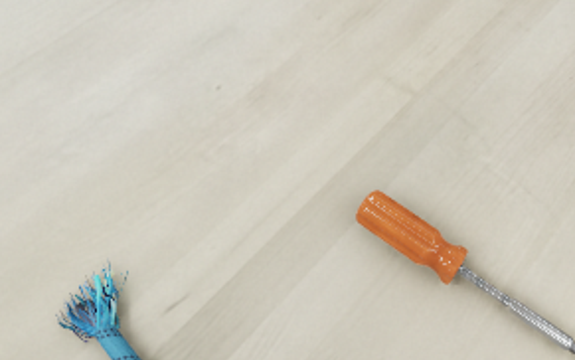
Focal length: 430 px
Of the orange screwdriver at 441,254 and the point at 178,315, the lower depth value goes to the orange screwdriver at 441,254.
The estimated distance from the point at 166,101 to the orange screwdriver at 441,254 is 30.0 cm.
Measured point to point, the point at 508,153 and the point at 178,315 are 28.5 cm apart.
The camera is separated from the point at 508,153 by 33.6 cm.
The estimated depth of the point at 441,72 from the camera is 38.5 cm.
